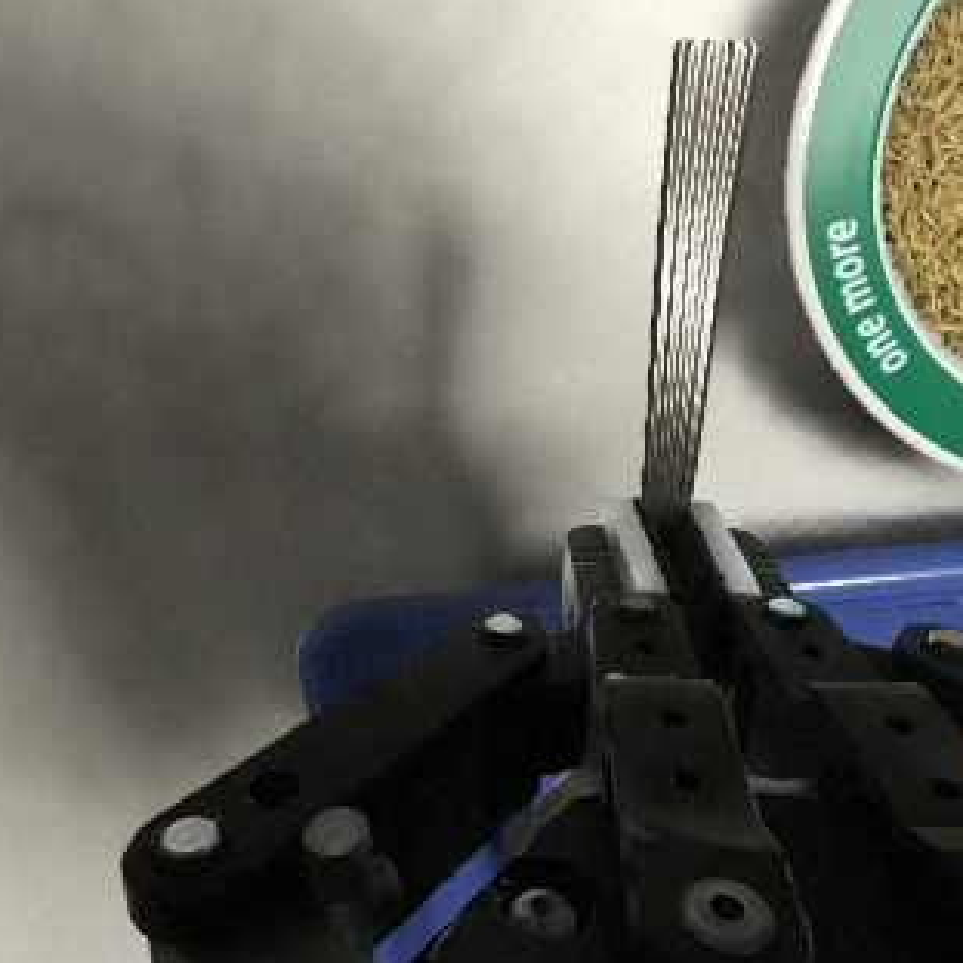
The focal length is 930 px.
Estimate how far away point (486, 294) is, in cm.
26.8
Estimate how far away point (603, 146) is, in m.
0.253
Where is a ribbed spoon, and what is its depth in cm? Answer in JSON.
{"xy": [696, 257], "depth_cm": 14.6}
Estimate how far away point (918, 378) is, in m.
0.224
